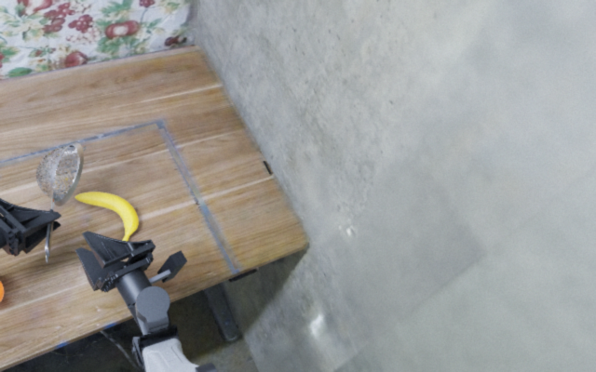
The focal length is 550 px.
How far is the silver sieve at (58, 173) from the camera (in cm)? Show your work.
Real size ≈ 12.1 cm
Edge pixels: (47, 196), (74, 142)
Apparent size = √((74 - 47)² + (196 - 142)²) = 60 px
Depth = focal length × real size / apparent size = 550 × 12.1 / 60 = 110.9 cm
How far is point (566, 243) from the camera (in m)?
0.774
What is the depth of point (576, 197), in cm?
74.1
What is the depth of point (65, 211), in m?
1.294
